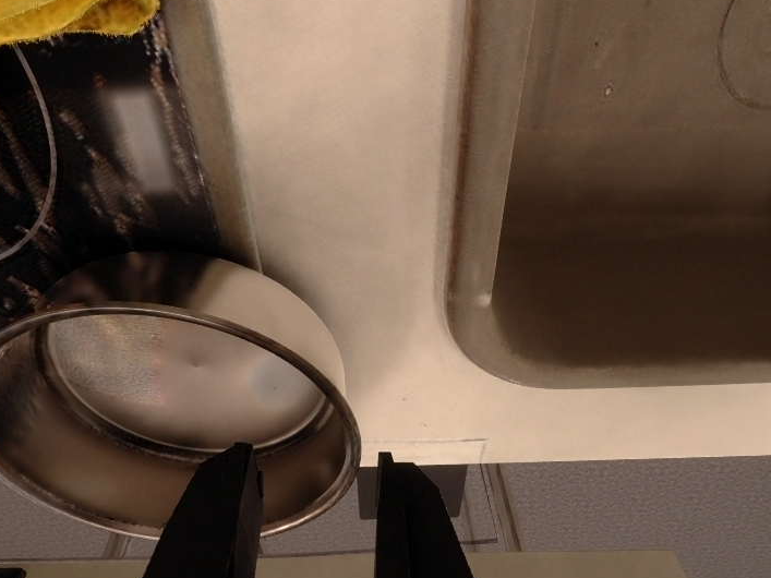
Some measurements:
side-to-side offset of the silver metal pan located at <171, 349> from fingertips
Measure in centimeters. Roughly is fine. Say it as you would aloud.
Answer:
Five centimetres to the left.
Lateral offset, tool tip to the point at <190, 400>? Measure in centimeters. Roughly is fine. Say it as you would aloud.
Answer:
Four centimetres to the left.
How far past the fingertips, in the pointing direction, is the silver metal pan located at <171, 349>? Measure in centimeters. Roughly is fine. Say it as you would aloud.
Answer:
Four centimetres.
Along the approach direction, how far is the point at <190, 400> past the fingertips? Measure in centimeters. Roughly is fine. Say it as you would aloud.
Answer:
Four centimetres.
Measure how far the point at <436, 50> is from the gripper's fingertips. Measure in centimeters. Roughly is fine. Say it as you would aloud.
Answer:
Nine centimetres.
